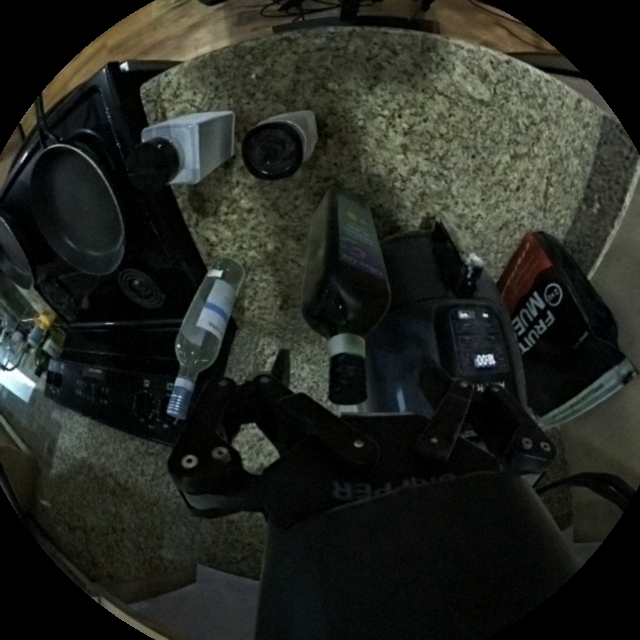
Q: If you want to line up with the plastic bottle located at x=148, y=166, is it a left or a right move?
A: For the plastic bottle located at x=148, y=166, it's left.
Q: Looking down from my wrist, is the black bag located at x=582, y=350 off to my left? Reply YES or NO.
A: NO.
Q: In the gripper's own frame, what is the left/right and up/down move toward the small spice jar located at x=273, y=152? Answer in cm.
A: The alignment correction needed for the small spice jar located at x=273, y=152 in the tool frame is 6.2 cm to the left and 15.3 cm up.
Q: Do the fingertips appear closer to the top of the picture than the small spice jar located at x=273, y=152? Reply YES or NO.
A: NO.
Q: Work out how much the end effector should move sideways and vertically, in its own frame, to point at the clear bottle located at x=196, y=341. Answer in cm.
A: Move the gripper 20.6 cm to the left and 5.4 cm down.
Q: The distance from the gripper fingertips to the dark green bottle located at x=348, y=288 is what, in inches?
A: I estimate 2.7 in.
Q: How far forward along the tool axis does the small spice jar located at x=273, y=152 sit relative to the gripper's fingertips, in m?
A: About 0.044 m, forward only.
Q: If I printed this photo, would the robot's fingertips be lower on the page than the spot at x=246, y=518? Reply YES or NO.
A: NO.
